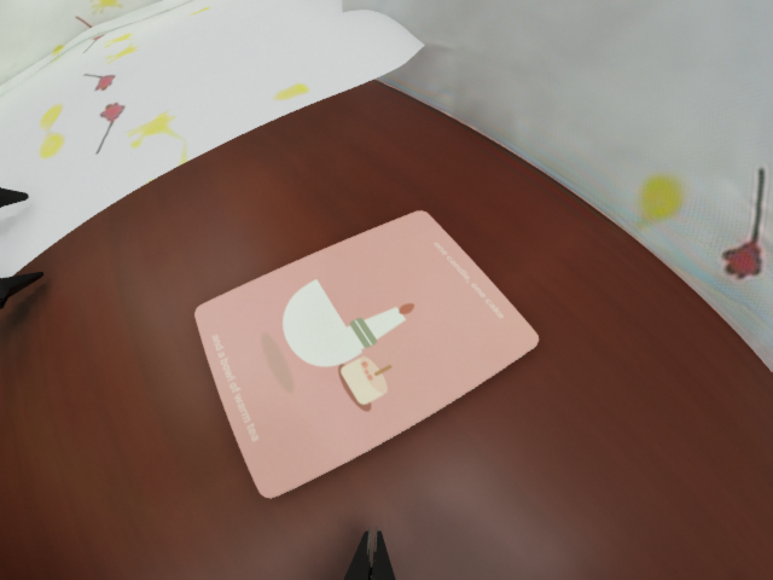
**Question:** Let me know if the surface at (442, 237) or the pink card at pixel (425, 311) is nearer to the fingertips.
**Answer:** pink card at pixel (425, 311)

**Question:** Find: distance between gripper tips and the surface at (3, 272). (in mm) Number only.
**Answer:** 266

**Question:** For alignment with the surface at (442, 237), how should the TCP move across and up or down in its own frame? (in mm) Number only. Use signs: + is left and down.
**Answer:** -33, -64

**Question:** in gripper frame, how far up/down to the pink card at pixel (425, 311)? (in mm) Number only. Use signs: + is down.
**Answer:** -35

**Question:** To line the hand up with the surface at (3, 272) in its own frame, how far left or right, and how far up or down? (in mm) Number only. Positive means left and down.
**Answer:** 247, -59

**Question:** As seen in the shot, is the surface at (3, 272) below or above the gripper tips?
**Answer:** above

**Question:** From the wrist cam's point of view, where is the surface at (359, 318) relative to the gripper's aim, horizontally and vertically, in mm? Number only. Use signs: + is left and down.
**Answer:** 8, -33

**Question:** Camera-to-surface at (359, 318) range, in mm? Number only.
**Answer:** 163

